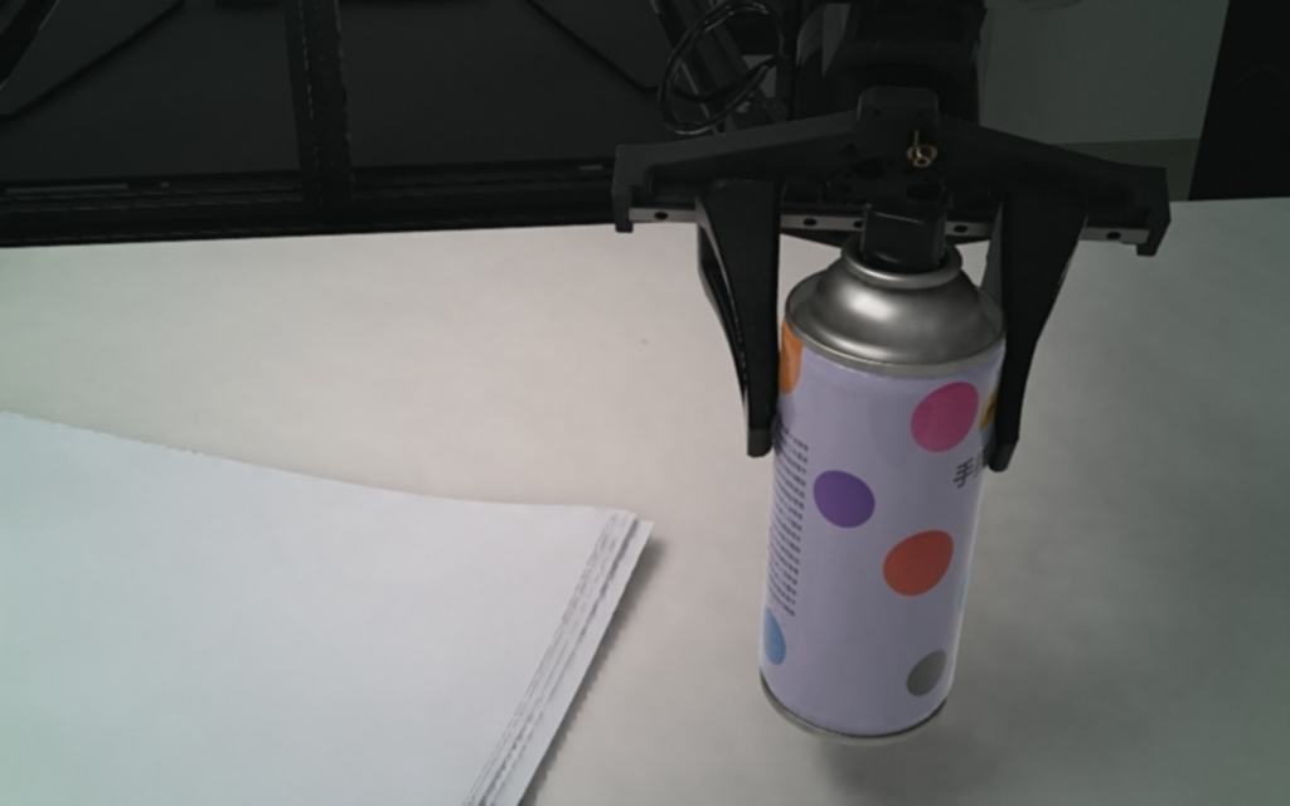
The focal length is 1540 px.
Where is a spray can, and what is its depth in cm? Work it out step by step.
Position in the image: (879, 432)
Endpoints: (773, 455), (982, 487)
Size in pixels = sqrt((982 - 773)^2 + (487 - 455)^2) = 211 px
Real size ≈ 5.8 cm
Distance from the camera = focal length * real size / size in pixels = 1540 * 5.8 / 211 = 42.3 cm
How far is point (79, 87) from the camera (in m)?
1.11
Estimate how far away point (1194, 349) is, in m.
0.76
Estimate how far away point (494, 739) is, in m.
0.51
